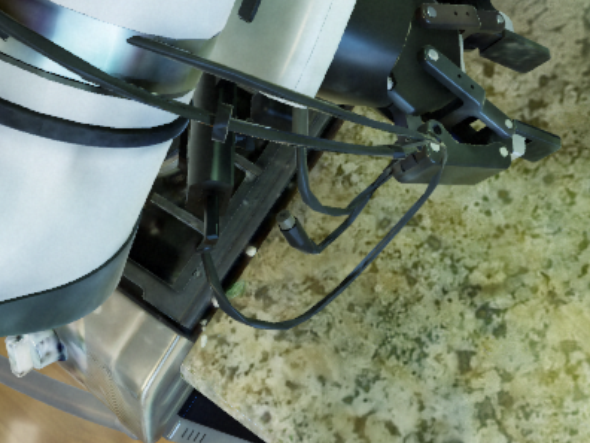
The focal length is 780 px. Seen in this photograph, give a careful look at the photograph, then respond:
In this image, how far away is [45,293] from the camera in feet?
0.835

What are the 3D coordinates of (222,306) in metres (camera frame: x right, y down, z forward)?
(-0.036, 0.042, 0.386)

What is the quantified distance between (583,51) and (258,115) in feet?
1.009

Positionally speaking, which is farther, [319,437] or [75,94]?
[319,437]

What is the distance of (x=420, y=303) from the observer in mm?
531

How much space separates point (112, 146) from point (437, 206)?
36.0cm

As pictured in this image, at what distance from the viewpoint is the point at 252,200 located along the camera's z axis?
0.590m

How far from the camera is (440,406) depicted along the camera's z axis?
0.498 m

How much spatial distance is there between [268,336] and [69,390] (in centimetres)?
26.2

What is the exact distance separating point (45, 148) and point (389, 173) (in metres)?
0.208

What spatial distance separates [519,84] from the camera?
0.569 meters

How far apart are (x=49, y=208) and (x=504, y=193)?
37.5 centimetres

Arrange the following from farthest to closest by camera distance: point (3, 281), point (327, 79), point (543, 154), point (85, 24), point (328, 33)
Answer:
point (543, 154), point (327, 79), point (328, 33), point (3, 281), point (85, 24)

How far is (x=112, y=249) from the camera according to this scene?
0.270 metres

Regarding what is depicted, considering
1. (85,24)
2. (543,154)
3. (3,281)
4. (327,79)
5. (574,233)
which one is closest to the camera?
(85,24)

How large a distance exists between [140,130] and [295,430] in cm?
34.2

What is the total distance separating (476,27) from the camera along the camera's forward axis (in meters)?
0.412

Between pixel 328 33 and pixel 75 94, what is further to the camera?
pixel 328 33

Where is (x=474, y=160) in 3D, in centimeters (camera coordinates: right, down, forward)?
(8.7, -3.0, 37.8)

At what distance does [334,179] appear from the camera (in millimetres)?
597

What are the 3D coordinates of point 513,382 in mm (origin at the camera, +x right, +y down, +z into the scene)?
(136, 101, 487)

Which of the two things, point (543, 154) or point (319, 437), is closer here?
point (543, 154)

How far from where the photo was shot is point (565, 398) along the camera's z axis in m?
0.471
